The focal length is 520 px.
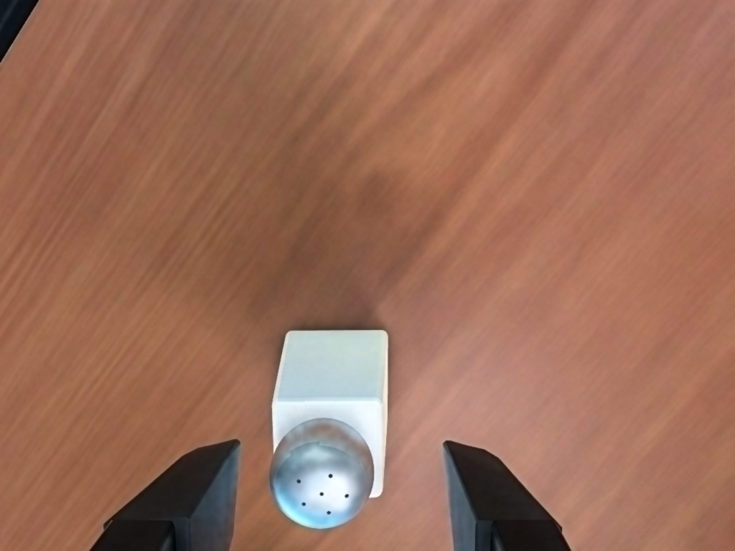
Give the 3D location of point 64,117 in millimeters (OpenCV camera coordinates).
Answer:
(-102, -53, 175)

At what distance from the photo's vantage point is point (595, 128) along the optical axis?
0.178 meters

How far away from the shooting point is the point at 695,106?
177 millimetres

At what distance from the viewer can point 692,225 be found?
184 millimetres

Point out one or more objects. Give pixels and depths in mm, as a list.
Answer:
- white shaker [352,387]: 142 mm

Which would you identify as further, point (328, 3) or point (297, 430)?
point (328, 3)

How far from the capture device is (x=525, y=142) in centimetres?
17.8

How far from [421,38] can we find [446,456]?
0.130 m

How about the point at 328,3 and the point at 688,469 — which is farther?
the point at 688,469

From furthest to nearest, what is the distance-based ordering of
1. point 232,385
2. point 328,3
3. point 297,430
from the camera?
point 232,385, point 328,3, point 297,430

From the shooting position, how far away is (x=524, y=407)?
196 millimetres

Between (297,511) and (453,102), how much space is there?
5.24 inches

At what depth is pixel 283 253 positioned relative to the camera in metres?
0.184

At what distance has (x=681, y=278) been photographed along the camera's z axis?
7.38 inches

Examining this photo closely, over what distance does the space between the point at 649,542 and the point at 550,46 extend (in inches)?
7.52

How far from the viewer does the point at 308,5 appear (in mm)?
170

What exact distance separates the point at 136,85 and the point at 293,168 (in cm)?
5.8

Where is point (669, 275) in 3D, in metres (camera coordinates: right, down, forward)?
(0.108, 0.000, 0.187)
